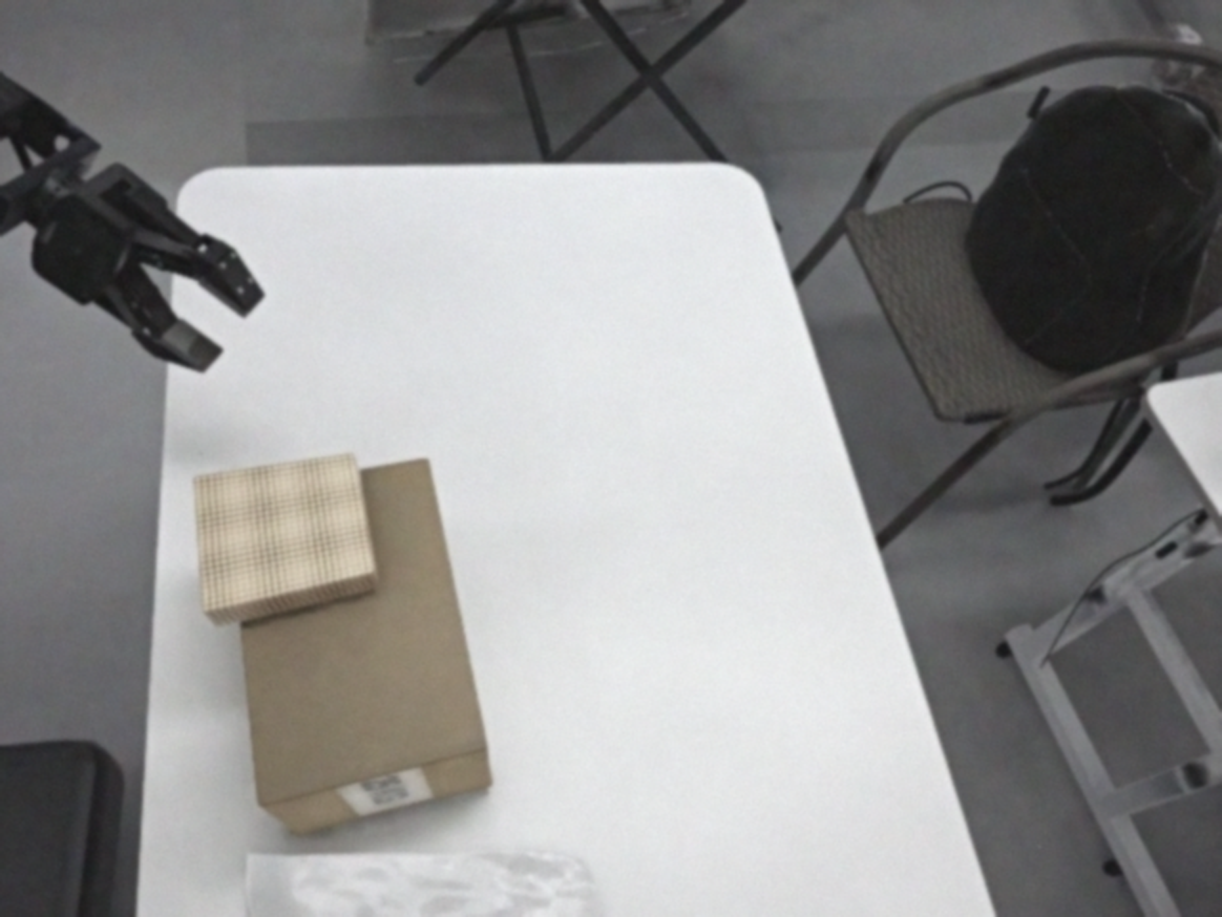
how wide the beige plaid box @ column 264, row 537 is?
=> Approximately 10.8 centimetres.
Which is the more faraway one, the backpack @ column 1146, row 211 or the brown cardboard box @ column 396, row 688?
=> The backpack.
